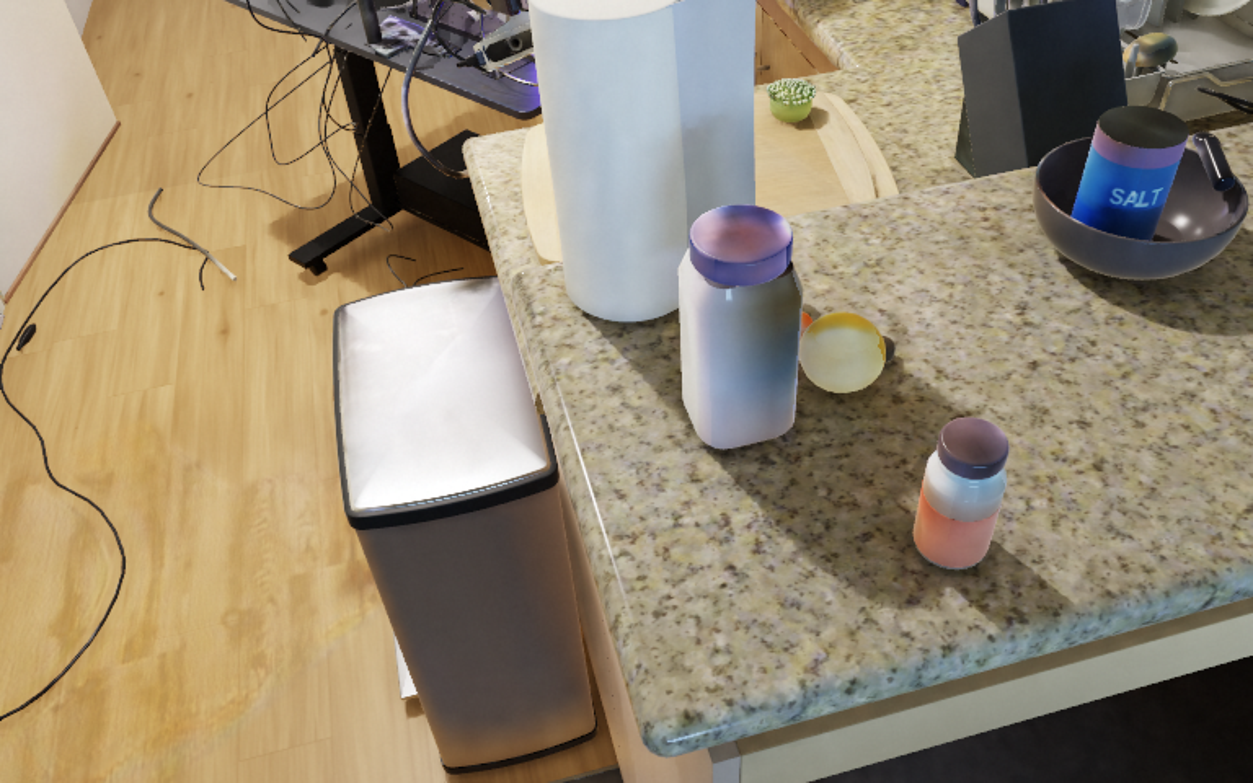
- the small bottle at (x=958, y=504) grasp width (centimeters): 5.0
- the stainless steel trash can at (x=457, y=576) camera depth (centimeters): 131.1
- the blue can at (x=1113, y=180) ↔ the small bottle at (x=958, y=504) distance (centimeters): 39.2
- the blue can at (x=1113, y=180) distance from viewpoint (centimeters): 88.6
